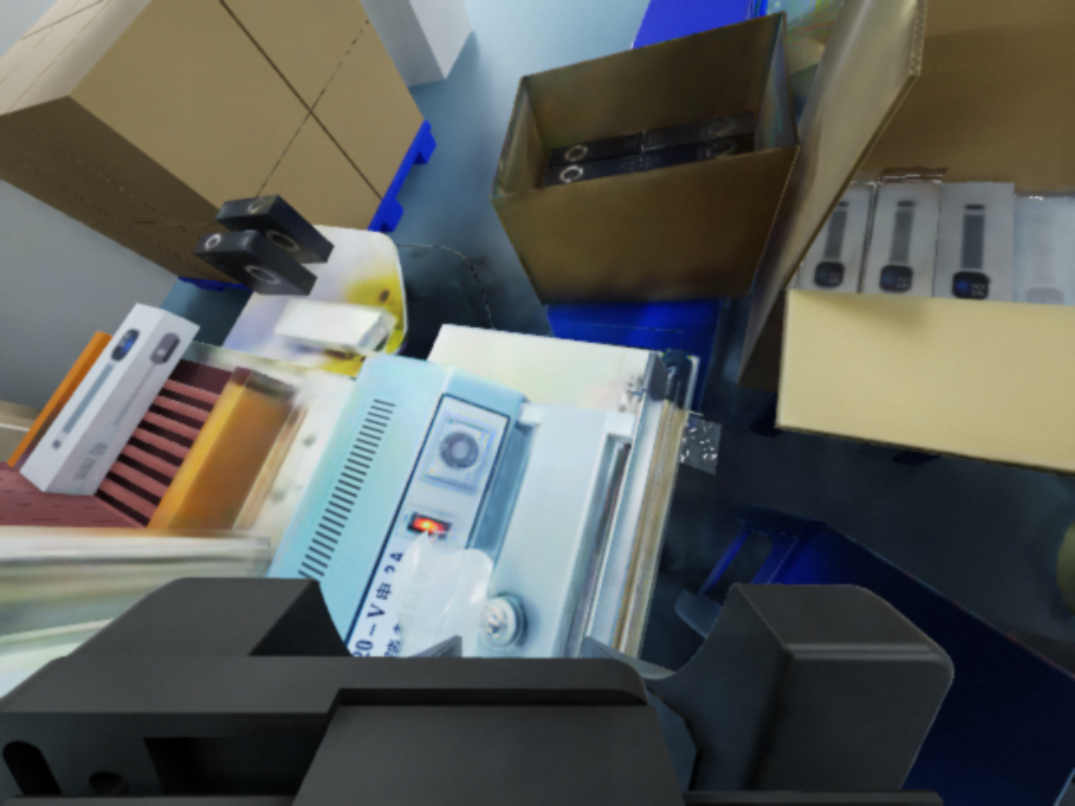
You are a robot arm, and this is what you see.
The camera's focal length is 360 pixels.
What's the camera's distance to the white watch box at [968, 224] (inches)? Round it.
20 inches
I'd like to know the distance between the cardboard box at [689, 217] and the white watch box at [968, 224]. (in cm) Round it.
42 centimetres
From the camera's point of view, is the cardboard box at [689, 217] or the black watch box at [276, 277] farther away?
The black watch box
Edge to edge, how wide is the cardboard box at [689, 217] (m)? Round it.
0.34 metres
